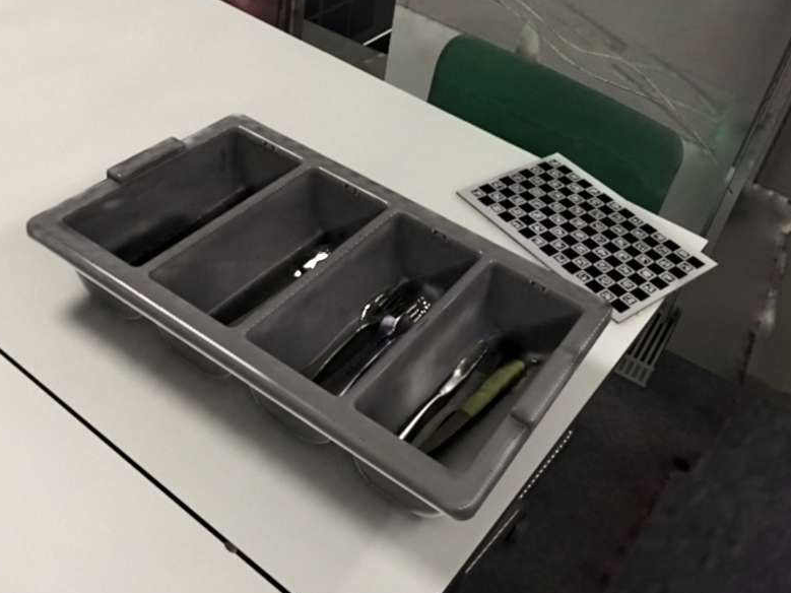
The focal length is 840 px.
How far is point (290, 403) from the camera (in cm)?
71.6
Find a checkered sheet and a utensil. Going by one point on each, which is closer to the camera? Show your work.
Checkered sheet: at (622, 236), depth ≈ 113.3 cm
Utensil: at (496, 386), depth ≈ 87.2 cm
Depths: 87.2 < 113.3
Closer to the camera: utensil
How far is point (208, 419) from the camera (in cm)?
80.5
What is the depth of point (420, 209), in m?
0.95
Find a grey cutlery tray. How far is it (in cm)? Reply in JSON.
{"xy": [227, 180], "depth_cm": 106.1}
